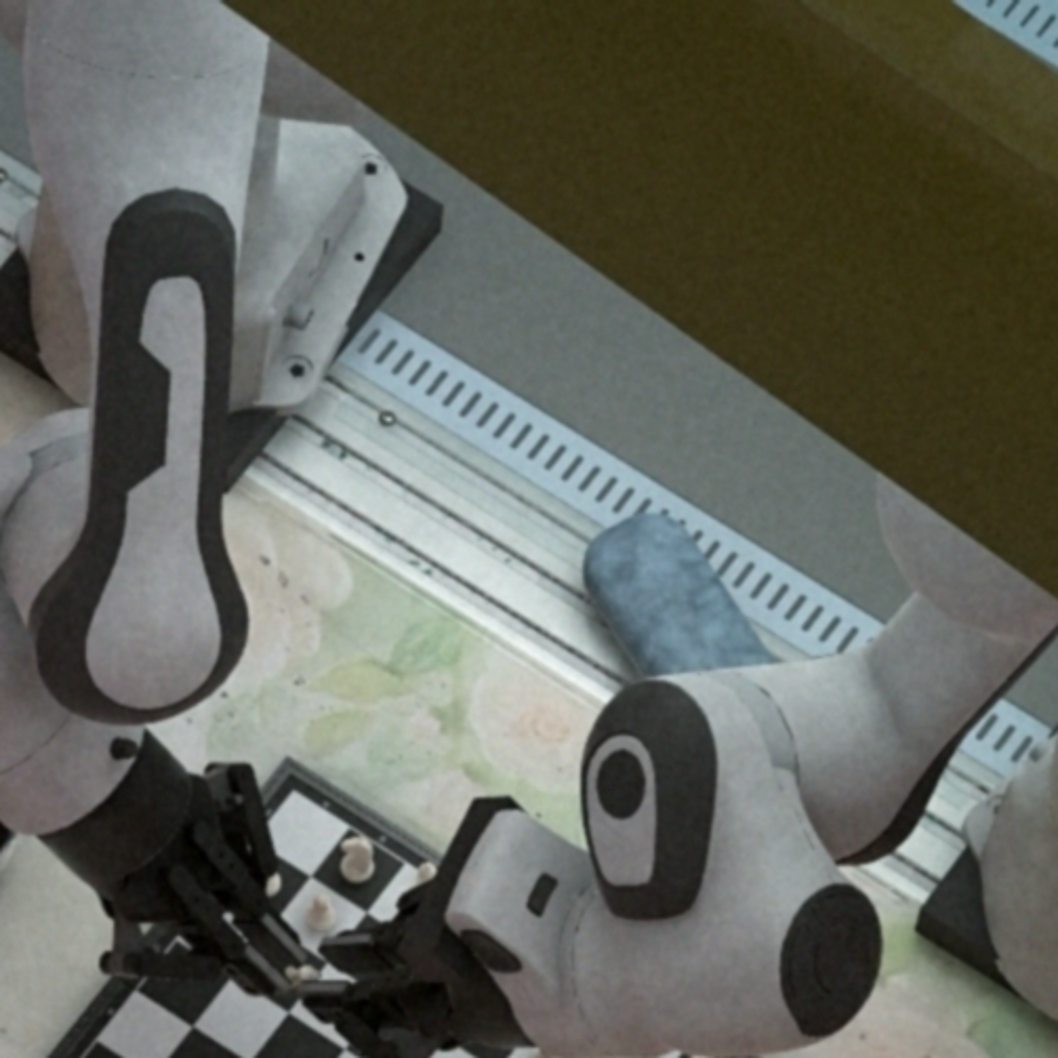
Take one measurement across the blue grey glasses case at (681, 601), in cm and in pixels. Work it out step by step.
Real span ≈ 6.2 cm
Endpoints: (620, 643), (719, 577)
Span in the image = √((719 − 620)² + (643 − 577)²) = 119 px
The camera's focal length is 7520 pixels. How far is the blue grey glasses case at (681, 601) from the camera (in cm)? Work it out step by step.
Depth = focal length × real span ÷ span in the image = 7520 × 6.2 ÷ 119 = 391.8 cm
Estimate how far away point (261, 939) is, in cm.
370.9
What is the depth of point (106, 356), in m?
3.392
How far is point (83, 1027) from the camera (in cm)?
385.7
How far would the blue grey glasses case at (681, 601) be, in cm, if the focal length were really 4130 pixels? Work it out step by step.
Depth = focal length × real span ÷ span in the image = 4130 × 6.2 ÷ 119 = 215.2 cm
